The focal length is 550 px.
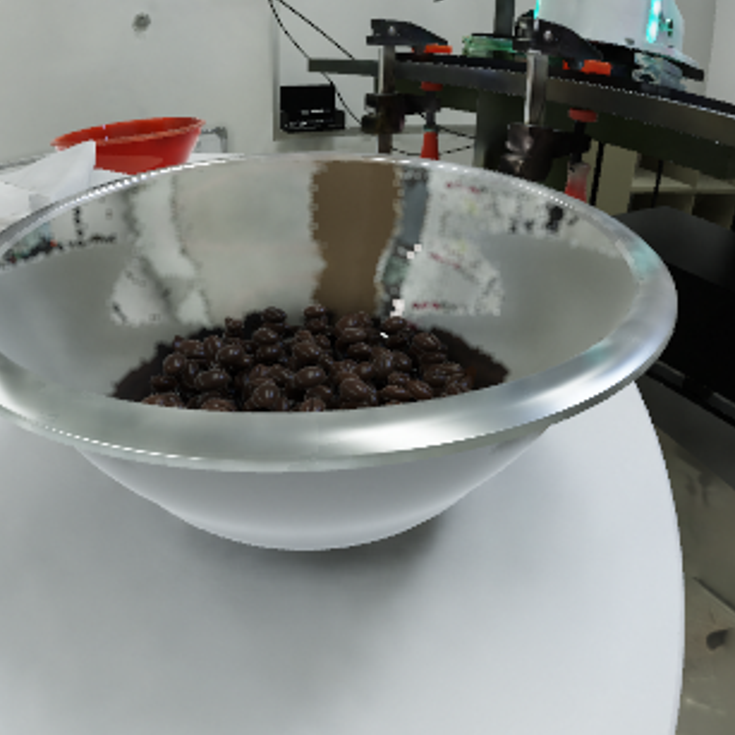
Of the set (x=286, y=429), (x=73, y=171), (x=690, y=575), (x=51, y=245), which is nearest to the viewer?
(x=286, y=429)

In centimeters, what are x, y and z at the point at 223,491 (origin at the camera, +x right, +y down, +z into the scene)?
(-2.5, 2.2, 9.3)

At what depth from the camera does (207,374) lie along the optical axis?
174 millimetres

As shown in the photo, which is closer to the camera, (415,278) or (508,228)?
(508,228)

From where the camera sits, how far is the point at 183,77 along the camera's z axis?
1.552 meters

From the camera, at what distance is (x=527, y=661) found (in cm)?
11.6

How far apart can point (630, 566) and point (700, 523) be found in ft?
3.861

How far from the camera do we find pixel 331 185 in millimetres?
229

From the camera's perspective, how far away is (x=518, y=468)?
0.577 ft

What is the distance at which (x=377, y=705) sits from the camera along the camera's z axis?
4.24 inches

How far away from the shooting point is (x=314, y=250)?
235mm

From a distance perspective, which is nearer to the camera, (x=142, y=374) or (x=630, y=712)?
(x=630, y=712)

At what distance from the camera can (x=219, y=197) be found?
0.716 feet

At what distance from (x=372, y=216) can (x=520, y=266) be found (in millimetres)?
71

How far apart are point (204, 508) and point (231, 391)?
9.4cm

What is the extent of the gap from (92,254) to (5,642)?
0.430ft

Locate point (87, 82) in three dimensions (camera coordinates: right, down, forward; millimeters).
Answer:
(-883, -892, 1422)
